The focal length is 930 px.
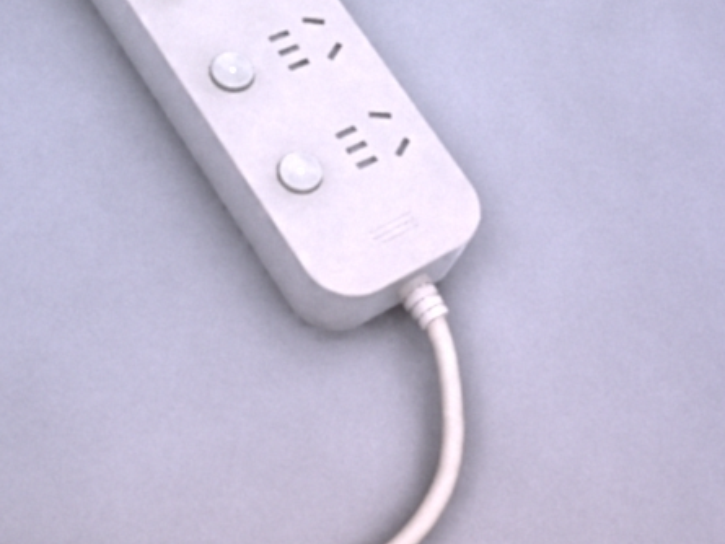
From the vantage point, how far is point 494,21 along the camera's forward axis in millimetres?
385

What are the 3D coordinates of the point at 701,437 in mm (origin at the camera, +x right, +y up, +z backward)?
(121, -60, -327)

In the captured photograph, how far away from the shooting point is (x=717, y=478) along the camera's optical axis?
1.056ft

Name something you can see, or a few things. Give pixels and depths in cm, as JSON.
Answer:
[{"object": "white power strip", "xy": [308, 85], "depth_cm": 31.6}]

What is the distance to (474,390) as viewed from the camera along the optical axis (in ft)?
1.044

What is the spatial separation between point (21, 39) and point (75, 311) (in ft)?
0.349

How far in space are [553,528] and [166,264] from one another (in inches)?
6.18

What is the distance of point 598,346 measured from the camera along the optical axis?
0.334 meters

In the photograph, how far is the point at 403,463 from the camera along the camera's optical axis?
0.993ft

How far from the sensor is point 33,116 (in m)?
0.328

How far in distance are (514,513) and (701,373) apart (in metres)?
0.092

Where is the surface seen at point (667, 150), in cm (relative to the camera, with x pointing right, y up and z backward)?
(12.3, 4.8, -37.6)

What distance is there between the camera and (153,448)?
289 millimetres

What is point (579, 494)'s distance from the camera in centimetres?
31.0

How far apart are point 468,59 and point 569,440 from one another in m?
0.157
